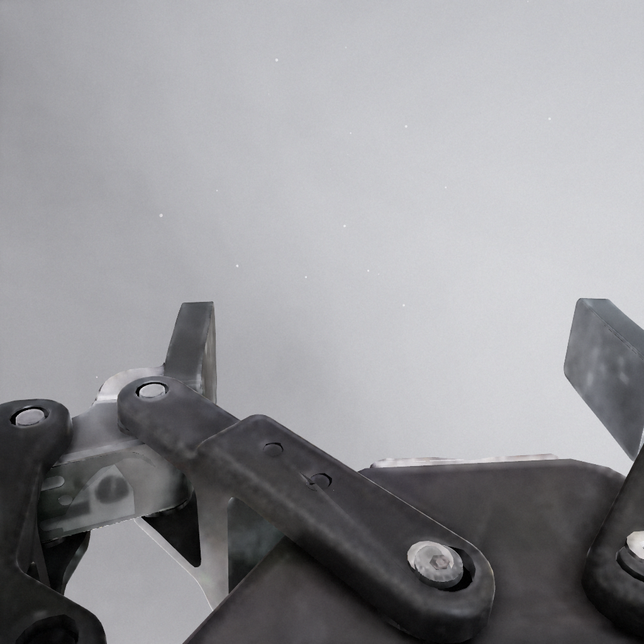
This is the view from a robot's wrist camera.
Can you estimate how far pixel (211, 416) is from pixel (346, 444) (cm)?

24 cm

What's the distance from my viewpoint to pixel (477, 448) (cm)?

34 cm

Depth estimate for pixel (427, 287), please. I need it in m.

0.33 m

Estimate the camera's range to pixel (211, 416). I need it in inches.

4 in

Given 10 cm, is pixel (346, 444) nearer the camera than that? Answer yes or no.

no

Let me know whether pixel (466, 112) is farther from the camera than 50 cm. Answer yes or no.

no

